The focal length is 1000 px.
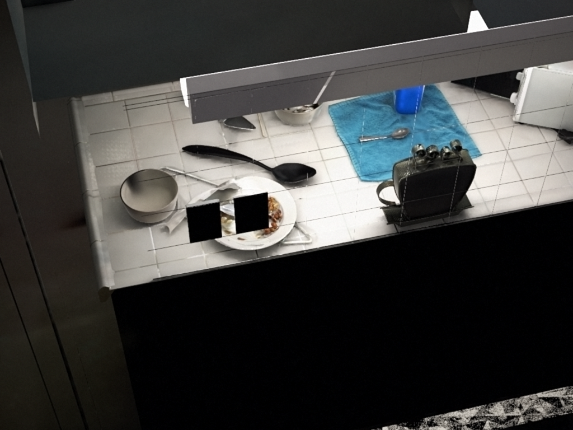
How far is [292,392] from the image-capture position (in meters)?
2.755

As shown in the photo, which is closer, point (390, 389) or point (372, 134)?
point (372, 134)

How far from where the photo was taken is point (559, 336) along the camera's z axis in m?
2.877

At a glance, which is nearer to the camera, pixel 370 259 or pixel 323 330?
pixel 370 259

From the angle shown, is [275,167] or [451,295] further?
[451,295]

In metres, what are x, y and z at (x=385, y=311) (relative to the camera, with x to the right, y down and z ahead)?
(0.251, 0.244, 2.555)

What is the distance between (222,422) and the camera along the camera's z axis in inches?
109.82

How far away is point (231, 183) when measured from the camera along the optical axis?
2.297 m

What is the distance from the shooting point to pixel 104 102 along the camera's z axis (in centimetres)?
258.0

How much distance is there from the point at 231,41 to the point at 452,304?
1.056 m

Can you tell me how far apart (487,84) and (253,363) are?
93.8 cm

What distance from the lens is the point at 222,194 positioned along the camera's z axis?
234.6cm

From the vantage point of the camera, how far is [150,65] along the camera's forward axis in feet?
6.065

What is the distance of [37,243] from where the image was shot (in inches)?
136.57

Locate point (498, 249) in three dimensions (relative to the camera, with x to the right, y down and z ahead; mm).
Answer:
(520, 86, 2467)

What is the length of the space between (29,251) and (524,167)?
3.962 feet

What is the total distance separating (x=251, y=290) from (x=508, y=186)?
660mm
